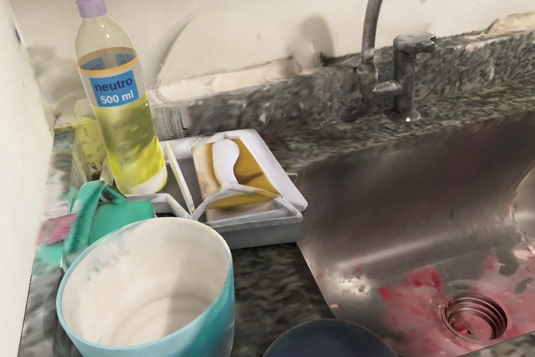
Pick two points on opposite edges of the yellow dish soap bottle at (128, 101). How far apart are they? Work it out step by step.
Actual size ≈ 5.7 cm
Opposite edges: (94, 113), (147, 96)
Size in pixels = √((147 − 94)² + (113 − 96)²) = 56 px
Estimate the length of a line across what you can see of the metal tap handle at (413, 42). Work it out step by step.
Actual size ≈ 5.2 cm
Opposite edges: (393, 42), (436, 42)
Size in pixels = 436 − 393 = 43 px
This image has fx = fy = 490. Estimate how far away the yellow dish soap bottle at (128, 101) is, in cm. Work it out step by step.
Depth = focal length × actual size ÷ size in pixels = 490 × 5.7 ÷ 56 = 49.9 cm
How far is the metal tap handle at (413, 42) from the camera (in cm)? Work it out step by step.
Depth = focal length × actual size ÷ size in pixels = 490 × 5.2 ÷ 43 = 59.3 cm
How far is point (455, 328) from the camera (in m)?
0.660
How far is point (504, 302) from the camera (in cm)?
64.8
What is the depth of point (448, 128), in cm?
64.9
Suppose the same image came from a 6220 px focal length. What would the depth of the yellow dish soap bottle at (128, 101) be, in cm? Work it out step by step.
Depth = focal length × actual size ÷ size in pixels = 6220 × 5.7 ÷ 56 = 633.1 cm
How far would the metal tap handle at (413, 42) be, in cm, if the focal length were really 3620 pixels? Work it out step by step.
Depth = focal length × actual size ÷ size in pixels = 3620 × 5.2 ÷ 43 = 437.8 cm
